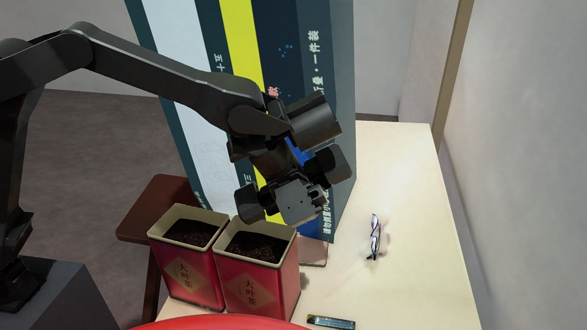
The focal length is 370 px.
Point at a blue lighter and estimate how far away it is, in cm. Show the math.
Pixel: (320, 320)
Edges: (306, 318), (355, 326)
Apparent span = sqrt((355 - 306)^2 + (326 - 318)^2) = 50 px
Real span: about 9.0 cm
Depth = focal length * real span / apparent span = 370 * 9.0 / 50 = 66.6 cm
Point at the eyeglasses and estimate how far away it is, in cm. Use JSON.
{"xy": [375, 219], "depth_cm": 87.8}
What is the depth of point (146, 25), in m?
0.625
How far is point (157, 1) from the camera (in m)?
0.589
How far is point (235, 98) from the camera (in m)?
0.420
